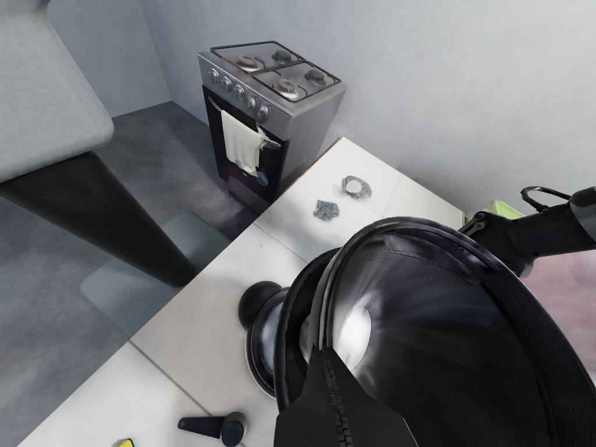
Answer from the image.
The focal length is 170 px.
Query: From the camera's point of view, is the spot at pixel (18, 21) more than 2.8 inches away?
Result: Yes
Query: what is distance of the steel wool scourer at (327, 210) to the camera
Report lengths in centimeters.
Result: 51.8 centimeters
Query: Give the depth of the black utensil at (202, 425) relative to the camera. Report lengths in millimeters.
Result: 264 millimeters
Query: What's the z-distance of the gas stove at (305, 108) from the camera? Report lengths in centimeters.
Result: 70.9 centimeters
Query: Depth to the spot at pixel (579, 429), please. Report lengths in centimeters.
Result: 7.6 centimeters
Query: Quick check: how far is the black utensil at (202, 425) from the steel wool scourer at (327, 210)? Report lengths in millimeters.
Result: 489 millimeters
